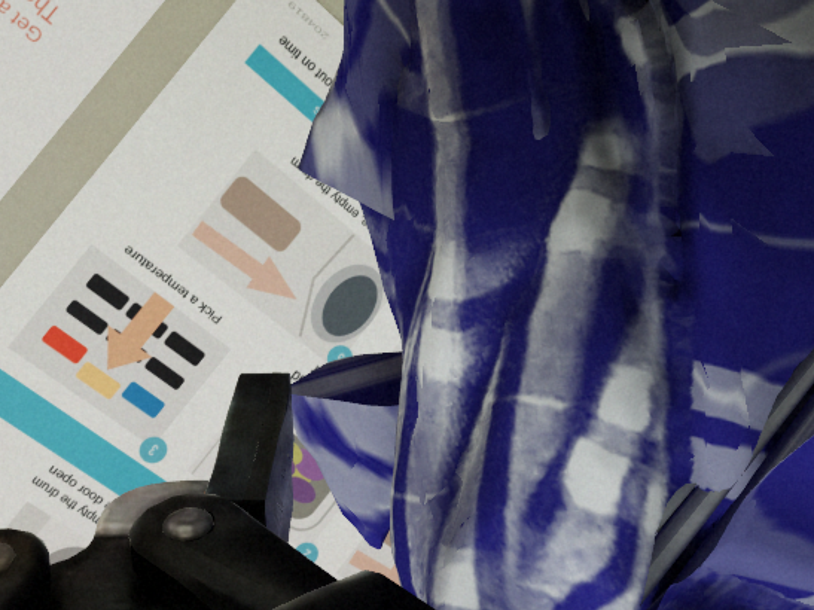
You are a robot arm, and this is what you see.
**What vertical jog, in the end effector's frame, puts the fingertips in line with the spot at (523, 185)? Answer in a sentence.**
From the hand camera's perspective, the spot at (523, 185) is offset from the gripper centerline by 3.0 cm up.

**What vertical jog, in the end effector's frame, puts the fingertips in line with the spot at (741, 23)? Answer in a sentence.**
From the hand camera's perspective, the spot at (741, 23) is offset from the gripper centerline by 5.4 cm up.

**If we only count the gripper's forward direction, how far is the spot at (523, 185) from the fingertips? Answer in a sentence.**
The remaining forward travel before the fingers are even with the spot at (523, 185) is 1.5 cm.

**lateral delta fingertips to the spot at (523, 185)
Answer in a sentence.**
Relative to the jaws, the side-to-side position of the spot at (523, 185) is 0.7 cm to the left.

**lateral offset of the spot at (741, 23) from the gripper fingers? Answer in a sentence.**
Measured sideways from the fingers, the position of the spot at (741, 23) is 2.5 cm to the right.

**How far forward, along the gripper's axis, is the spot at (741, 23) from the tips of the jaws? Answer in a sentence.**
Only counting the approach direction, the spot at (741, 23) is forward of the fingertip plane by 2.0 cm.

